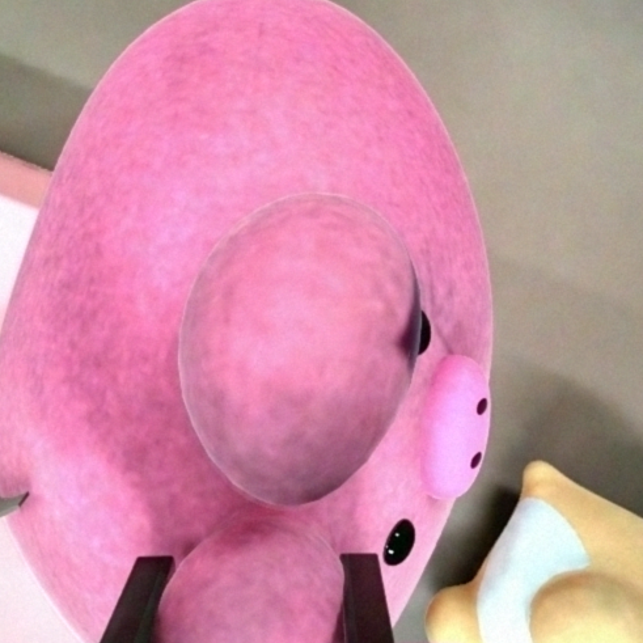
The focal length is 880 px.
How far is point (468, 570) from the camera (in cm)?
52.8
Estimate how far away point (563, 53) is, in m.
0.486
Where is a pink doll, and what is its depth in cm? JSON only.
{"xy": [287, 329], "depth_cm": 10.4}
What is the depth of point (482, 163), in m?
0.494
